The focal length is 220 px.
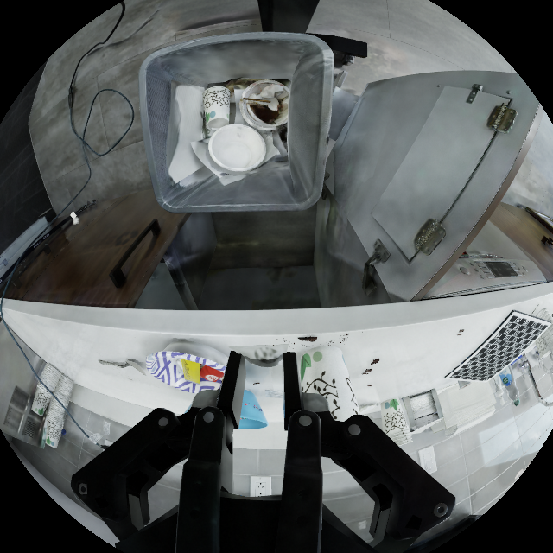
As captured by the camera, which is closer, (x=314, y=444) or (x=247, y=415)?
(x=314, y=444)

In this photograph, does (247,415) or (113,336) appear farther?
(247,415)

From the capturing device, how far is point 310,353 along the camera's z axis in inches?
10.66

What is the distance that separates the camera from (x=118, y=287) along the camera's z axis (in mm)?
341

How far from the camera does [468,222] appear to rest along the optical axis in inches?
7.89

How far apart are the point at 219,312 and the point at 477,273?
48.2cm

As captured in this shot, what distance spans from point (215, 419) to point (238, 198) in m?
0.483

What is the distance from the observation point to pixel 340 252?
2.193 ft

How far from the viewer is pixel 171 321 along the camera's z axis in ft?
0.898

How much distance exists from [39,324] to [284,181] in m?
0.761

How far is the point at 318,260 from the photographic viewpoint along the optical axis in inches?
42.90

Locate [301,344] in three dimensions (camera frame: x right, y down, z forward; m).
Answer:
(0.033, 0.087, 0.270)

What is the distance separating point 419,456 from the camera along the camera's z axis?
471 mm

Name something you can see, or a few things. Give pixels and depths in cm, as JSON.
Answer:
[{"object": "open cabinet door", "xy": [441, 134], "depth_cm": 23.5}, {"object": "checkered board", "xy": [504, 346], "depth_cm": 30.4}, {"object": "small grey packet", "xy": [264, 358], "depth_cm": 10.3}]

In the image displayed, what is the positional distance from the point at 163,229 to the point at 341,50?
0.850 meters

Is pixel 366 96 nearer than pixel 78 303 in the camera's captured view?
No

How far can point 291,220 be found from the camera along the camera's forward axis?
109.4 centimetres

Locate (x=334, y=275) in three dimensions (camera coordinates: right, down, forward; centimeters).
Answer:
(20.6, -0.5, 75.1)
